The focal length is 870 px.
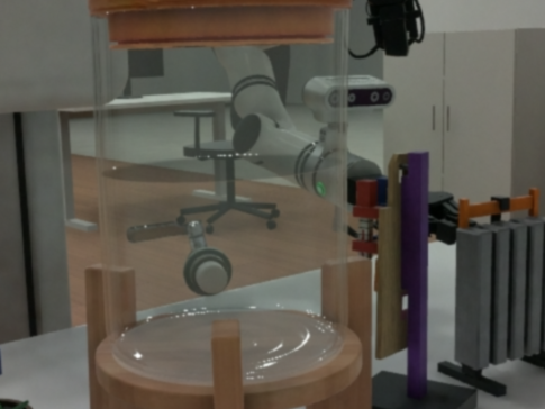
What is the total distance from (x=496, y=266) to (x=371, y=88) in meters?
0.27

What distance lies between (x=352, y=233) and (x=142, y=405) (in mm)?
472

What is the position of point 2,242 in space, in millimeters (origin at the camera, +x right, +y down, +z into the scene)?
(-337, 47, 1070)

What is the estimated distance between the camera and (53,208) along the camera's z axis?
3.660 feet

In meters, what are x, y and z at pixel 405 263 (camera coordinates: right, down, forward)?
(0.099, 0.044, 0.653)

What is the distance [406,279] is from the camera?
0.66 m

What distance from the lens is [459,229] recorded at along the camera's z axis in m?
0.72

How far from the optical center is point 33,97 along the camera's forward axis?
89.0 centimetres

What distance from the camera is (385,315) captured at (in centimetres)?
64.6

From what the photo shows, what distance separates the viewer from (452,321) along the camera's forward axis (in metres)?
0.90

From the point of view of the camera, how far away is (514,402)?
0.69 metres

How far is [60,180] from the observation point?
1.12 metres

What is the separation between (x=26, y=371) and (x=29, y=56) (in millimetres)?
317
